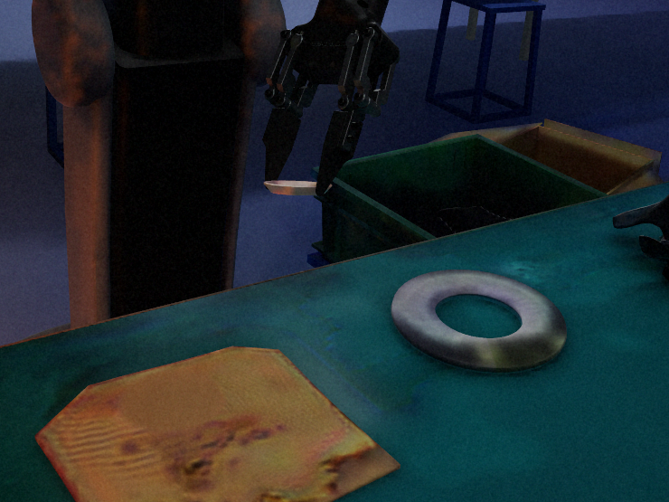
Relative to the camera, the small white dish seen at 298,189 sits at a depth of 0.598 m.
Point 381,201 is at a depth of 1.666 m.
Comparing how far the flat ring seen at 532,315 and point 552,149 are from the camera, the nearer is the flat ring seen at 532,315.
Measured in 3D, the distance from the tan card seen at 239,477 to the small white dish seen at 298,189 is 0.206 m.
